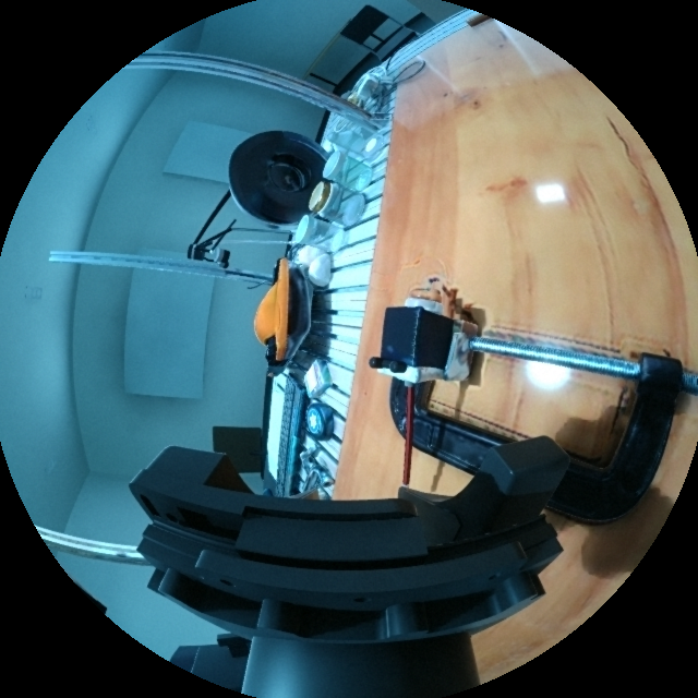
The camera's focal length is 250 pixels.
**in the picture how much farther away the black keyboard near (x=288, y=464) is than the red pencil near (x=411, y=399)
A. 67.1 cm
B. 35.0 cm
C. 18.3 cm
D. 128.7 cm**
B

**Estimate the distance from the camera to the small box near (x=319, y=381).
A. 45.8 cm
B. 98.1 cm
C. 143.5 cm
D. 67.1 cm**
A

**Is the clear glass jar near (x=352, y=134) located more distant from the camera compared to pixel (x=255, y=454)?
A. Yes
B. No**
B

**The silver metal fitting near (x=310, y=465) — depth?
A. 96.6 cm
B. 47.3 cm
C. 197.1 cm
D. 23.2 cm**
B

